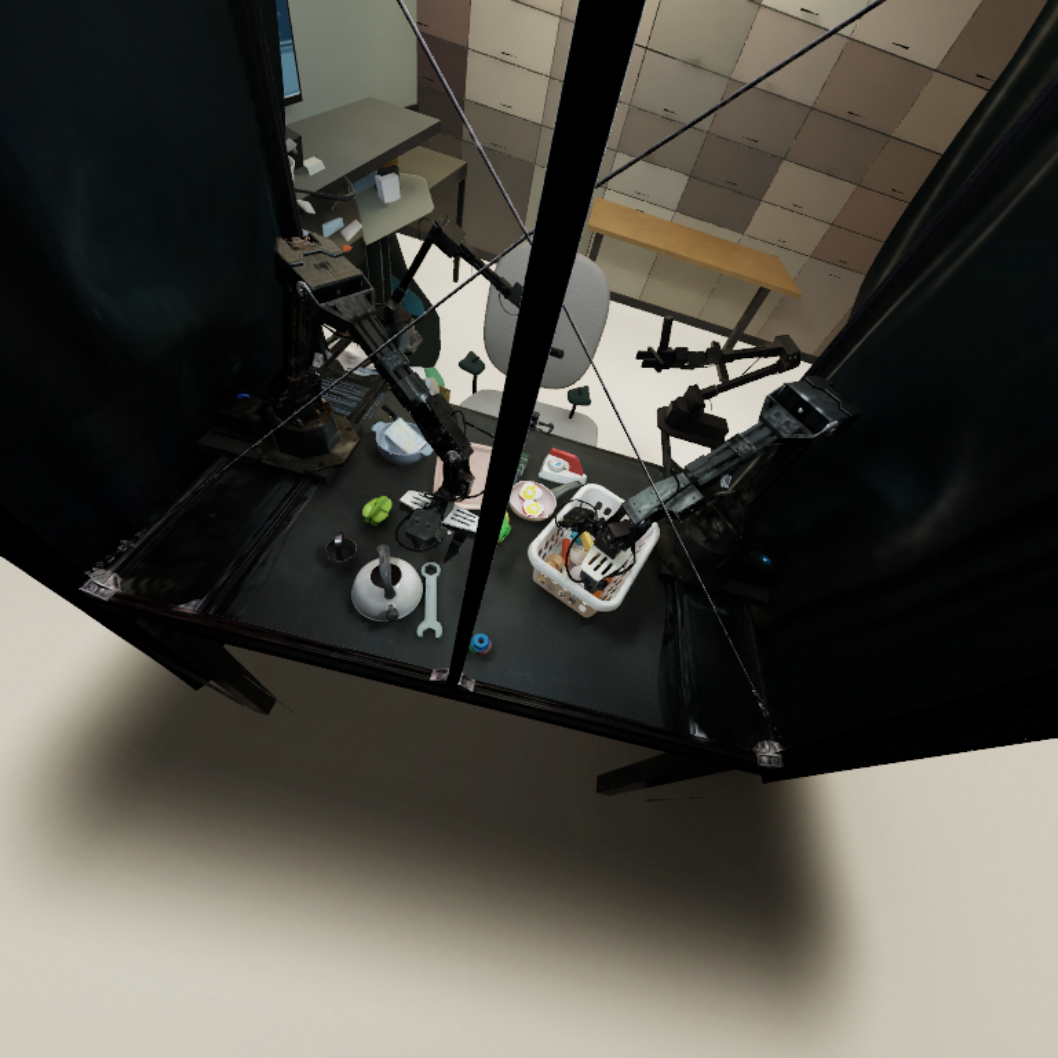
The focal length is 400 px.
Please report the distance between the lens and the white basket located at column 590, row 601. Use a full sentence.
Measured from the camera, the white basket located at column 590, row 601 is 727 mm away.
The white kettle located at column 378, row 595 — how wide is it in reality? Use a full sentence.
A gripper closing on the white kettle located at column 378, row 595 needs an opening of about 117 mm.
